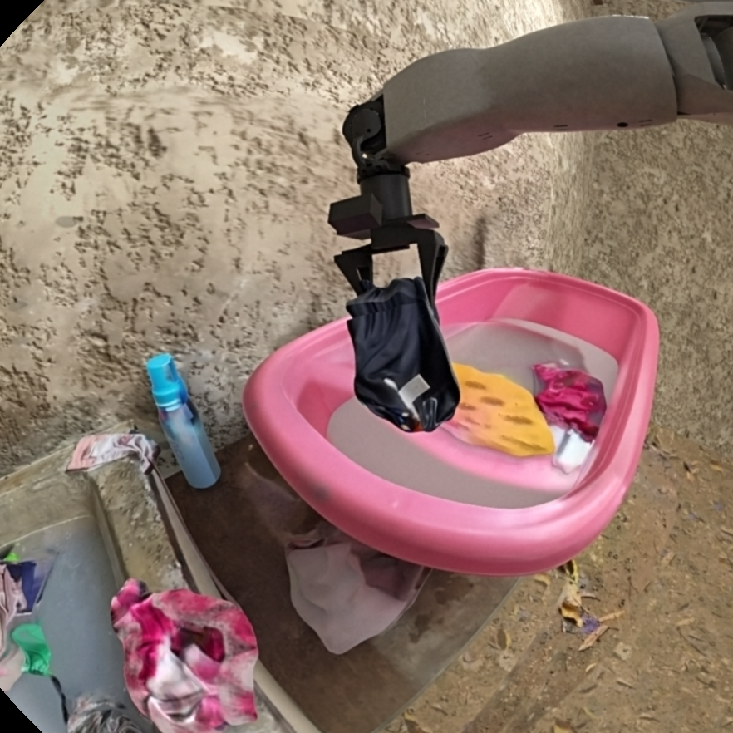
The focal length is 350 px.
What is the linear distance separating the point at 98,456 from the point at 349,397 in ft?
1.260

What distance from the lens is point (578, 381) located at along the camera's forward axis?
20.87 inches

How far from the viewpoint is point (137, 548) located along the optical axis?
258mm

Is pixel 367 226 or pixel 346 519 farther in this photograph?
pixel 367 226

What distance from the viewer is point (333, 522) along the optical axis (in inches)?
9.40

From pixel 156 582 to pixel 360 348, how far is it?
0.294 meters

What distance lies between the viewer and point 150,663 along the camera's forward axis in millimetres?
140

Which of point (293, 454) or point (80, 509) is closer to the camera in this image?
point (293, 454)

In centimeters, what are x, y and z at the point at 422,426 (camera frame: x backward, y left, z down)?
(-32.7, -5.4, 5.8)

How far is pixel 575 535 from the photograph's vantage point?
7.58 inches

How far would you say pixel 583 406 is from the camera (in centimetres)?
45.8

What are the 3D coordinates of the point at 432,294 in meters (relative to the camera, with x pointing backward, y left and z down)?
(-0.368, -0.072, -0.079)

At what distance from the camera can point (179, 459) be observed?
45.7 centimetres

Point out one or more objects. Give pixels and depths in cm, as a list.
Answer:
- magenta garment (566, 403): 47.6 cm
- navy garment (47, 559): 26.2 cm
- black garment (397, 341): 31.8 cm
- bottle (174, 426): 42.3 cm
- pink plastic basin (519, 514): 21.2 cm

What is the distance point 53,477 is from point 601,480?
64.4cm

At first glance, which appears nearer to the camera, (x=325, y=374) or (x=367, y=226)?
(x=367, y=226)

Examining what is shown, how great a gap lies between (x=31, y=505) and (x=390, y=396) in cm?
52.6

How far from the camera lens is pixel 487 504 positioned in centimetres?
35.1
